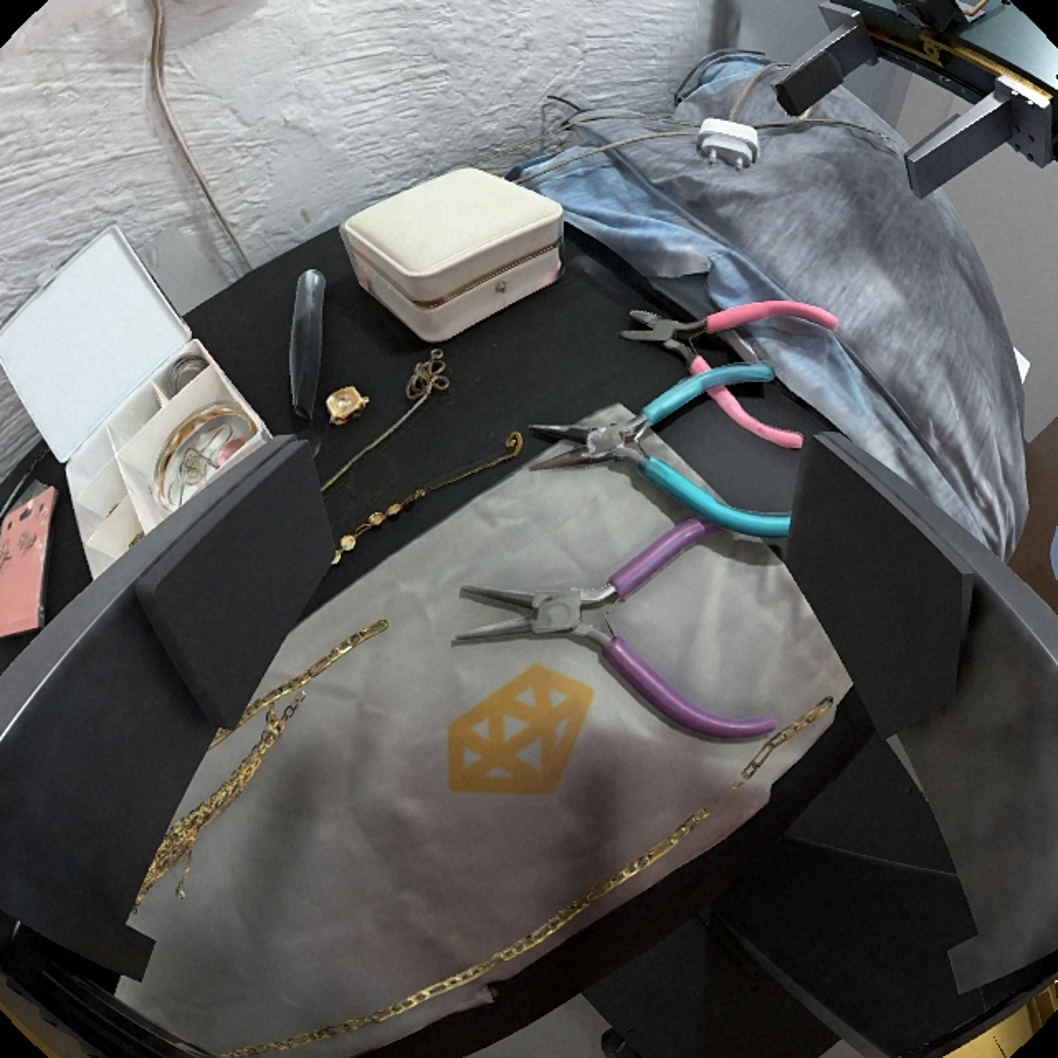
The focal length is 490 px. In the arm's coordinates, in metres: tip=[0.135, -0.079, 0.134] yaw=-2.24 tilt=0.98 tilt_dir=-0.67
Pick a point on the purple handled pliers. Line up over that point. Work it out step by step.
Purple handled pliers: pixel (566, 620)
Spot straight below the gripper: (558, 641)
Error right in the picture: about 0.003 m
Error up in the picture: about 0.006 m
Picture right, in the arm's axes = (cos(yaw), sin(yaw)) = (cos(-2.24), sin(-2.24)) = (-0.620, -0.784)
Picture up, in the arm's axes = (-sin(yaw), cos(yaw)) = (0.784, -0.620)
Move = error right * picture right + error up * picture up = 0.003 * (-0.620, -0.784) + 0.006 * (0.784, -0.620) = (0.003, -0.006) m
Target = tip + move = (0.135, -0.079) + (0.003, -0.006) = (0.138, -0.085) m
Length of the move = sqrt(0.003^2 + (-0.006)^2) = 0.007 m
Lined up to begin with (within 0.02 m)? 0.007 < 0.02, so yes
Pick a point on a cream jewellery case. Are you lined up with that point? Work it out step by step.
Cream jewellery case: pixel (465, 220)
Spot straight below the gripper: (558, 641)
Error right in the picture: about -0.045 m
Error up in the picture: about 0.198 m
Picture right, in the arm's axes = (cos(yaw), sin(yaw)) = (cos(-2.24), sin(-2.24)) = (-0.620, -0.784)
Picture up, in the arm's axes = (-sin(yaw), cos(yaw)) = (0.784, -0.620)
Move = error right * picture right + error up * picture up = -0.045 * (-0.620, -0.784) + 0.198 * (0.784, -0.620) = (0.183, -0.087) m
Target = tip + move = (0.135, -0.079) + (0.183, -0.087) = (0.318, -0.166) m
Length of the move = sqrt(0.183^2 + (-0.087)^2) = 0.203 m
Lined up (within 0.02 m)? 0.203 >= 0.02, so no
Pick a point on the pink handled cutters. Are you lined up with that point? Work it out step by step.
Pink handled cutters: pixel (825, 319)
Spot straight below the gripper: (558, 641)
Error right in the picture: about 0.129 m
Error up in the picture: about 0.135 m
Picture right, in the arm's axes = (cos(yaw), sin(yaw)) = (cos(-2.24), sin(-2.24)) = (-0.620, -0.784)
Picture up, in the arm's axes = (-sin(yaw), cos(yaw)) = (0.784, -0.620)
Move = error right * picture right + error up * picture up = 0.129 * (-0.620, -0.784) + 0.135 * (0.784, -0.620) = (0.026, -0.185) m
Target = tip + move = (0.135, -0.079) + (0.026, -0.185) = (0.161, -0.264) m
Length of the move = sqrt(0.026^2 + (-0.185)^2) = 0.187 m
Lined up (within 0.02 m)? 0.187 >= 0.02, so no
